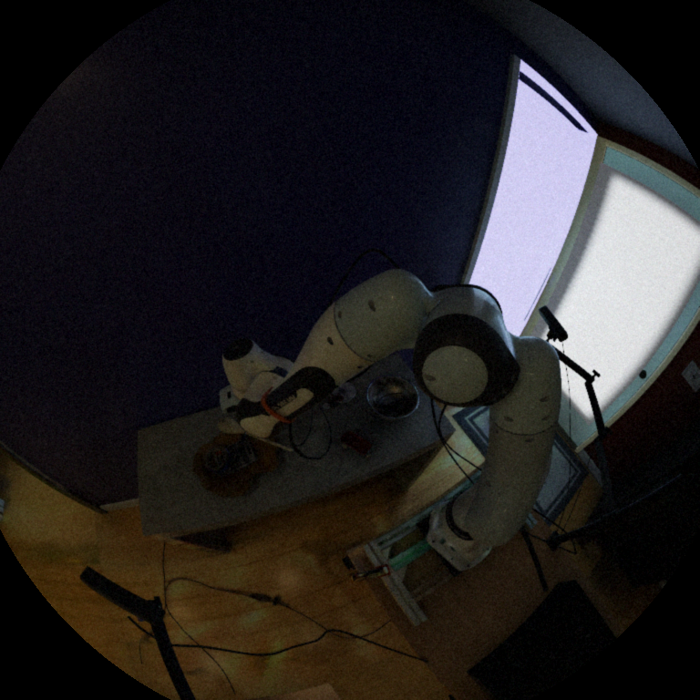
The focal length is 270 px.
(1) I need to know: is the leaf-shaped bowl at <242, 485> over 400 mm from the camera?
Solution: Yes.
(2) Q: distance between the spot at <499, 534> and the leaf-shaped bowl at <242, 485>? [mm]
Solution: 713
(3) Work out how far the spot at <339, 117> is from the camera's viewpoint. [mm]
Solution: 487
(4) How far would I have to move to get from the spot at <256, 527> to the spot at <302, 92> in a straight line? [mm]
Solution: 1847
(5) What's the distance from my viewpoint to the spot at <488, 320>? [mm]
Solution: 262
